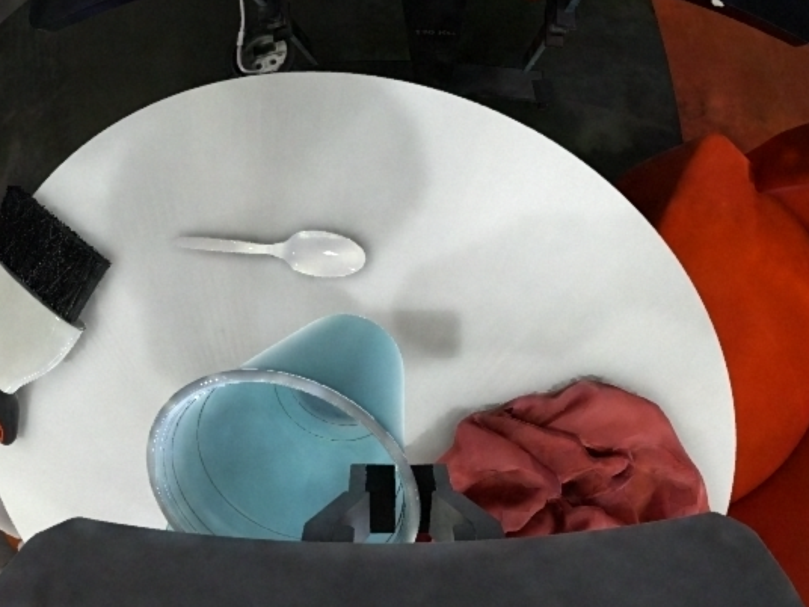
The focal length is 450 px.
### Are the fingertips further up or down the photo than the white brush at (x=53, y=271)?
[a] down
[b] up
a

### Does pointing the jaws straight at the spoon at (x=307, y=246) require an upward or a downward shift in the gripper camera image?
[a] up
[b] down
a

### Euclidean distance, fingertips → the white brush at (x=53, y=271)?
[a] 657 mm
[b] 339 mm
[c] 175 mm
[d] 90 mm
b

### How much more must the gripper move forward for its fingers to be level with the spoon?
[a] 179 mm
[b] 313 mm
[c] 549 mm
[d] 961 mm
a

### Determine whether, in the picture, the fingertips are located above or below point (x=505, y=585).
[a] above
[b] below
a

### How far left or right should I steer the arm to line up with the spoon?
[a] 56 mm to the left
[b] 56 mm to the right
a

